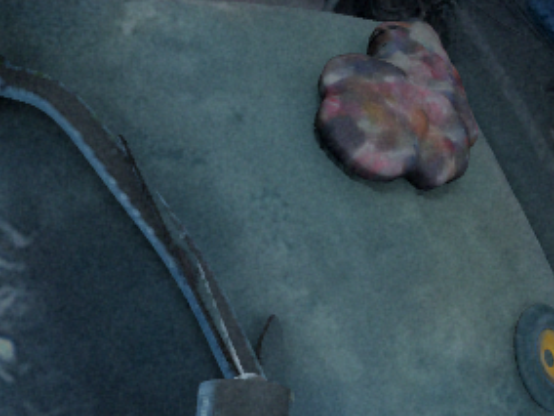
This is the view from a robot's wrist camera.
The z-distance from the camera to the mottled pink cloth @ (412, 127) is 15.4in.
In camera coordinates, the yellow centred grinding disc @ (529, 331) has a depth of 16.1in.
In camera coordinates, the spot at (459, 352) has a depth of 14.7in.
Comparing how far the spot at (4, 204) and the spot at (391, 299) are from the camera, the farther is the spot at (391, 299).
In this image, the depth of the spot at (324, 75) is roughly 15.8in.
